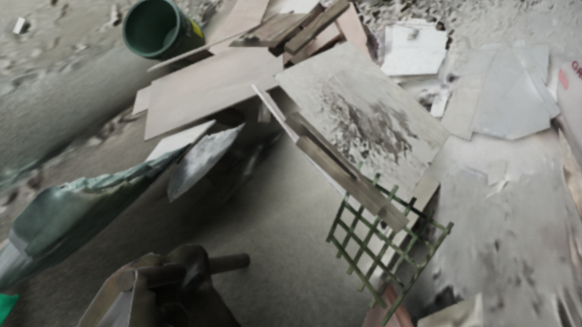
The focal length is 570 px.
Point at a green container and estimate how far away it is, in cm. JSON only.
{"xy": [144, 36], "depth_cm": 245.7}
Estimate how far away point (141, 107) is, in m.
2.311
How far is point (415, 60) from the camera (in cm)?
219.4
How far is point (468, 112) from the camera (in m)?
2.134
